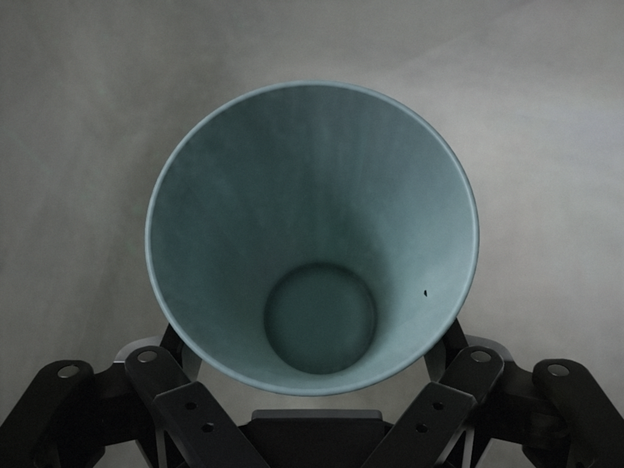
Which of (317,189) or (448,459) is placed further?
(317,189)

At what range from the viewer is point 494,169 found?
13.37 inches

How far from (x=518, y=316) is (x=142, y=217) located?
0.198 meters

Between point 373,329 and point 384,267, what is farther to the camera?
point 373,329

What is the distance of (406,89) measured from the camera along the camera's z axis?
0.339 meters

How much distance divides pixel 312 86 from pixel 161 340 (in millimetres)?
86

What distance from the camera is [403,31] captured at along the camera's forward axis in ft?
1.034

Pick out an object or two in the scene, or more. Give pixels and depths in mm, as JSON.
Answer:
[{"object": "teal cup", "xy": [309, 288], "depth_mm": 291}]

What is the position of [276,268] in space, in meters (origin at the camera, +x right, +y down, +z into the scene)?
(-0.016, 0.015, 0.281)

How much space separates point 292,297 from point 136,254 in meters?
0.089

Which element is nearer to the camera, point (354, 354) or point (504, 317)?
point (354, 354)

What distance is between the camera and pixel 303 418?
0.143 meters

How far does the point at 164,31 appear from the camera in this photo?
0.315 meters

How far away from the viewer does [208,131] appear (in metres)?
0.182

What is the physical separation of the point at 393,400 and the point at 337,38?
0.186m

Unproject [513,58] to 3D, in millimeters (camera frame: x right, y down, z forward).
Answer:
(102, -88, 317)

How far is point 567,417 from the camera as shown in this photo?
0.145 m

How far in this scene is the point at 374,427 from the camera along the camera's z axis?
0.462 feet
